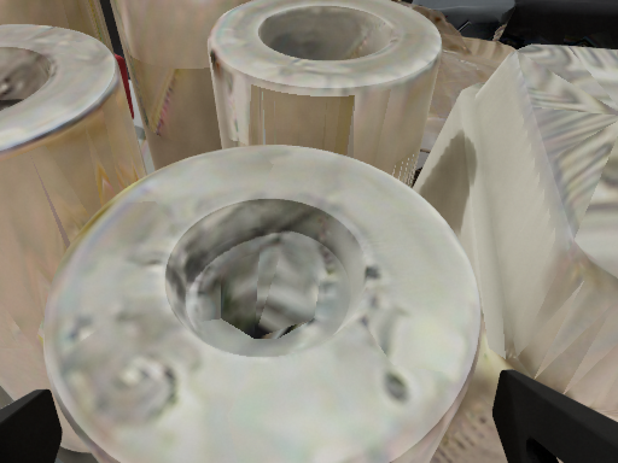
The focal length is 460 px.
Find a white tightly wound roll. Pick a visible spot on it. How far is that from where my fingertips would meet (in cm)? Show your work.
Where the fingertips would meet: pixel (282, 400), depth ~ 10.6 cm
White tightly wound roll: pixel (328, 252), depth ~ 11.5 cm
Forward = object depth - fingertip depth = 11.5 - 10.6 = 0.9 cm
Right of the fingertips ~ 1.1 cm
Down from the fingertips ~ -3.3 cm
Total distance = sqrt(forward**2 + right**2 + down**2) = sqrt(0.9**2 + 1.1**2 + (-3.3)**2) = 3.6 cm
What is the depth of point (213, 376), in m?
0.082
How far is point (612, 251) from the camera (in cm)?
11.4
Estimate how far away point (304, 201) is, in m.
0.116
